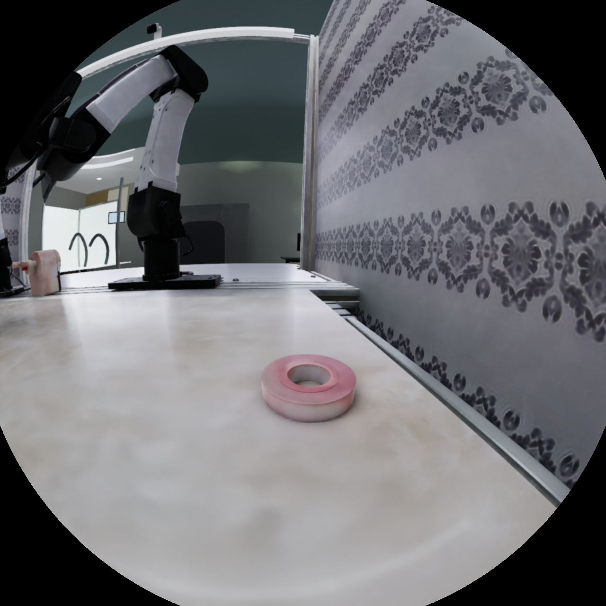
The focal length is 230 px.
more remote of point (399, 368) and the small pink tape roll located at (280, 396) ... point (399, 368)
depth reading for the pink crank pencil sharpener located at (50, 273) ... 24 centimetres
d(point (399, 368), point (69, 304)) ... 38 centimetres
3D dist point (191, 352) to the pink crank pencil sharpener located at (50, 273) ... 45 centimetres
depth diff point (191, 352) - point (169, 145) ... -14 centimetres
